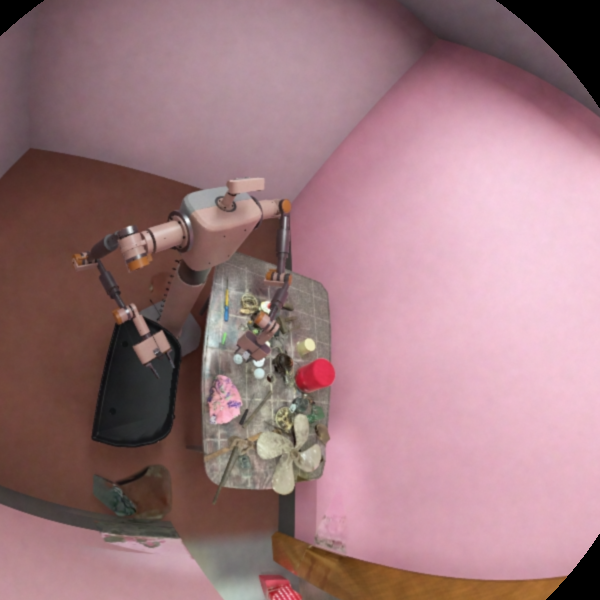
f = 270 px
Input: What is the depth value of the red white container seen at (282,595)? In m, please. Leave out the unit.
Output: 1.16
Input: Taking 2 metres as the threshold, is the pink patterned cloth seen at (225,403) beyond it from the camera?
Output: nope
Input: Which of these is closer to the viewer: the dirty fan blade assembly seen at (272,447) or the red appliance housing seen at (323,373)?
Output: dirty fan blade assembly
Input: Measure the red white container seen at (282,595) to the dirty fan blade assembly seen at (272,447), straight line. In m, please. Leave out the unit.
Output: 1.52
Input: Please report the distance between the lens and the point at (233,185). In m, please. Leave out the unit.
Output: 0.83
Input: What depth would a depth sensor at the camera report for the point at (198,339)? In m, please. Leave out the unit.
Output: 1.99
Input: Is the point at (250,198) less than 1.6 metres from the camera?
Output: yep
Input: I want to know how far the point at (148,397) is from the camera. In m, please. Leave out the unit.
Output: 1.26
